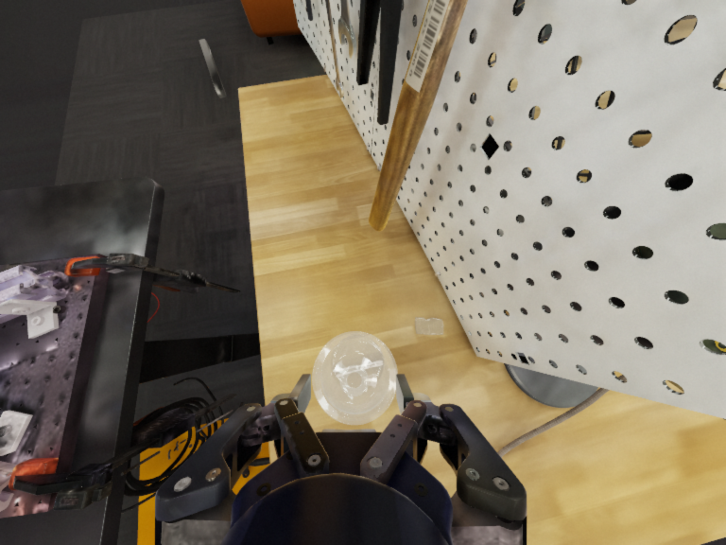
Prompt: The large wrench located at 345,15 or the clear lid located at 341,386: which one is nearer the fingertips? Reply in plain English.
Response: The answer is the clear lid.

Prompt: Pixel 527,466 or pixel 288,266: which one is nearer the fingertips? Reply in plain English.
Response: The answer is pixel 288,266.

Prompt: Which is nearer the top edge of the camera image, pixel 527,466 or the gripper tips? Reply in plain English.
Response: The gripper tips are closer to the top edge than pixel 527,466.

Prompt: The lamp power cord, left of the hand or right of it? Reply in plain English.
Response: Right for the lamp power cord.

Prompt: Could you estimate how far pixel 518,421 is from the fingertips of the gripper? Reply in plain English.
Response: Looks like 29 cm.

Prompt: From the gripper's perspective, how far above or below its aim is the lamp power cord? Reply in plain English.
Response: Moving 8 cm down aligns it.

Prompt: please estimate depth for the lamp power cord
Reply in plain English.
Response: Somewhere near 26 cm.

